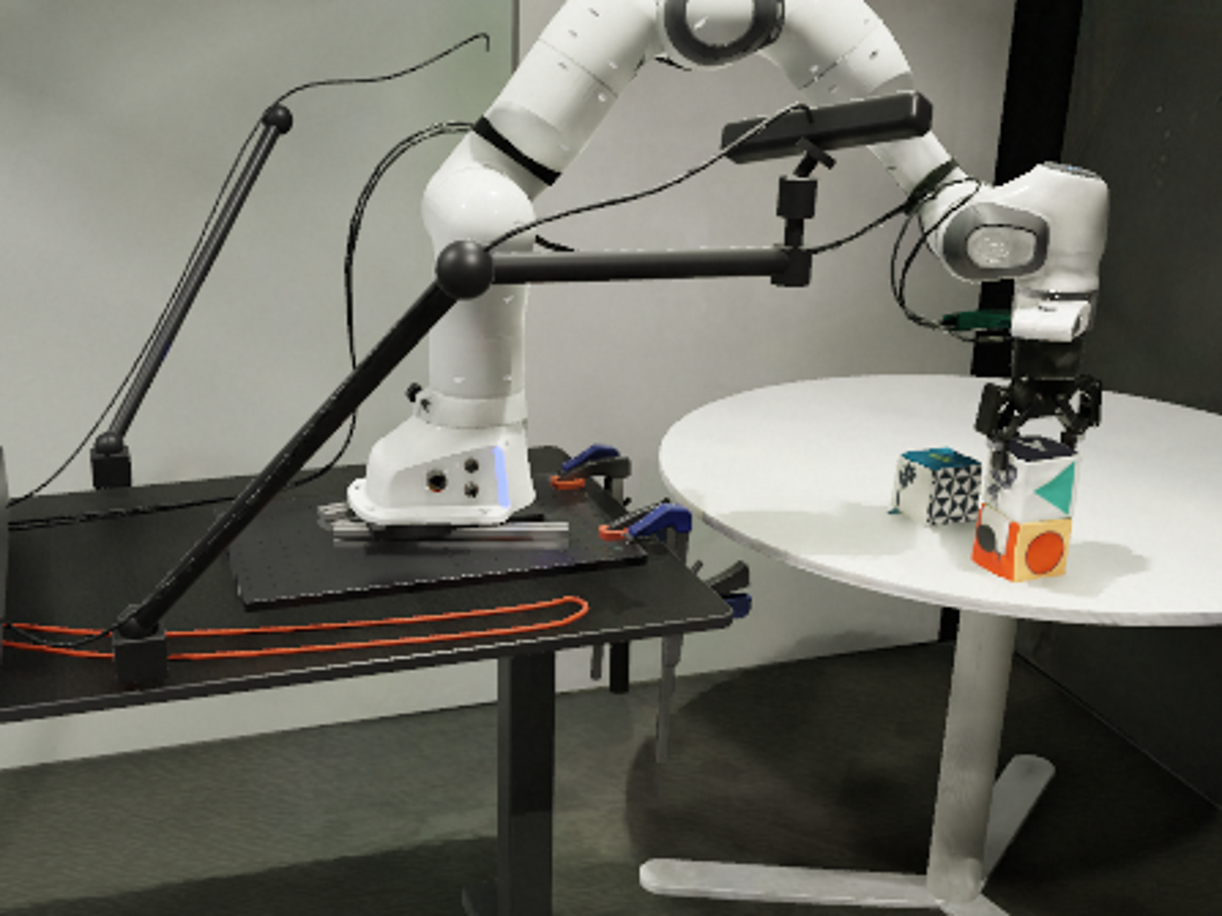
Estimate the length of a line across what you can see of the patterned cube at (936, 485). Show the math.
True span ≈ 10.8 cm
Edges: (931, 527), (941, 448)
Span in the image = √((941 - 931)² + (527 - 448)²) = 80 px
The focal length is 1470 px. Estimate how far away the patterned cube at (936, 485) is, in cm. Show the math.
Distance from the camera = focal length × true span / span in the image = 1470 × 10.8 / 80 = 198.5 cm
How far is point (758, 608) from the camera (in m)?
3.073
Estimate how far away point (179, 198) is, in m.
2.488
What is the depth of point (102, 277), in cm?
249.9
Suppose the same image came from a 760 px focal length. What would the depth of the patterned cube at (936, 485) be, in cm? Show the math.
Distance from the camera = focal length × true span / span in the image = 760 × 10.8 / 80 = 102.6 cm
